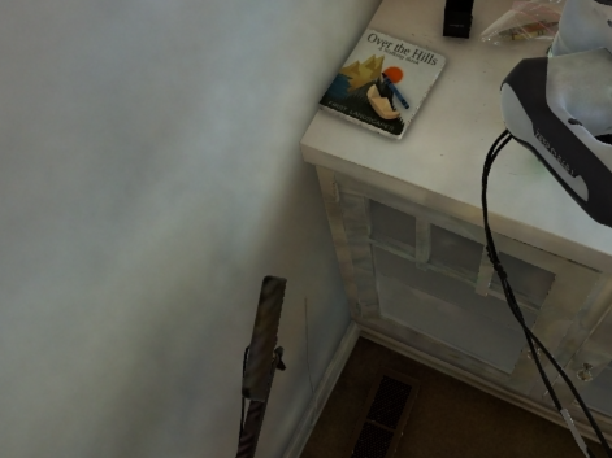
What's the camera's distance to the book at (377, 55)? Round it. 4 feet
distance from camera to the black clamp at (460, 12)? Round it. 4 feet
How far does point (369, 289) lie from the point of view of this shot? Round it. 6 feet
